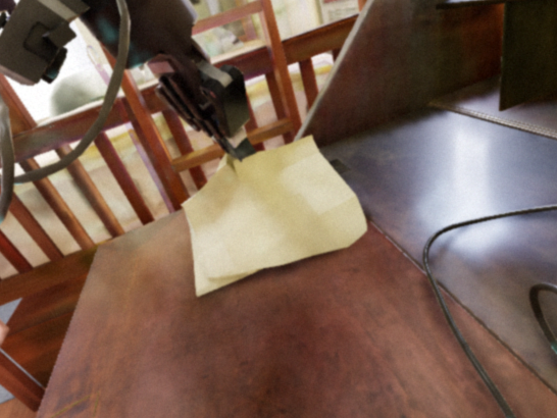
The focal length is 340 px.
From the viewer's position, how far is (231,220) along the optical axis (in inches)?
13.24

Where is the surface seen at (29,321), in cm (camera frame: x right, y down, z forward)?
(-89.1, 40.3, 118.2)

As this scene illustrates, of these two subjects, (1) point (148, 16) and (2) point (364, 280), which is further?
(2) point (364, 280)

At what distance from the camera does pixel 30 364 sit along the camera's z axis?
1209 mm

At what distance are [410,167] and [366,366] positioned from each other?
0.255 metres

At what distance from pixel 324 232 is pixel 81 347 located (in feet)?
0.846

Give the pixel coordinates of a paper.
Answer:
(258, 192)

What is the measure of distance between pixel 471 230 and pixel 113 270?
0.395m

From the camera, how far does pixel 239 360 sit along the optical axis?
25.1 centimetres

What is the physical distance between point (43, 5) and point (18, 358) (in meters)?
1.456

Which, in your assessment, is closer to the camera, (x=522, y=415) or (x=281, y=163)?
(x=522, y=415)

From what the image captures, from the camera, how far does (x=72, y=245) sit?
105.1 centimetres

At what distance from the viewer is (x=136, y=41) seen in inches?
9.16

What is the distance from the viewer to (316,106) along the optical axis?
0.494m

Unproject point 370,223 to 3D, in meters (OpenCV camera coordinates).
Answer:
(0.090, 0.015, 0.333)

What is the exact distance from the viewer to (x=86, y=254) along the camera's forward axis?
103.5 cm

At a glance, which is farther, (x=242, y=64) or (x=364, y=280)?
(x=242, y=64)

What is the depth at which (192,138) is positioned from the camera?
3.263 feet
